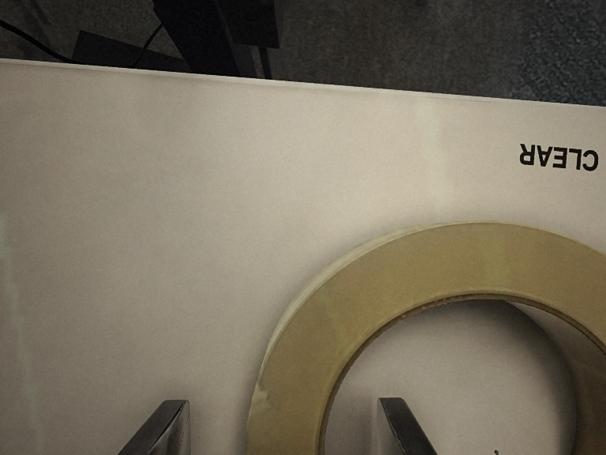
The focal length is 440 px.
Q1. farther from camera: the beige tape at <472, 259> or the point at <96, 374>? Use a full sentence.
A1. Of the pair the beige tape at <472, 259> and the point at <96, 374>, the one farther out is the point at <96, 374>.

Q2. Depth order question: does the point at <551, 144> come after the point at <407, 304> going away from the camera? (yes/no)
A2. yes

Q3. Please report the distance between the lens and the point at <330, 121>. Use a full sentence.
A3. The camera's distance to the point at <330, 121> comes out to 13.2 centimeters.

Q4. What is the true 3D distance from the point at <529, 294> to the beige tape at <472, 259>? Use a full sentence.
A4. The real-world distance between the point at <529, 294> and the beige tape at <472, 259> is approximately 1.6 centimeters.

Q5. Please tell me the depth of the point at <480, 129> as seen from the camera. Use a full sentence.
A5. The point at <480, 129> is at a depth of 13.2 centimeters.

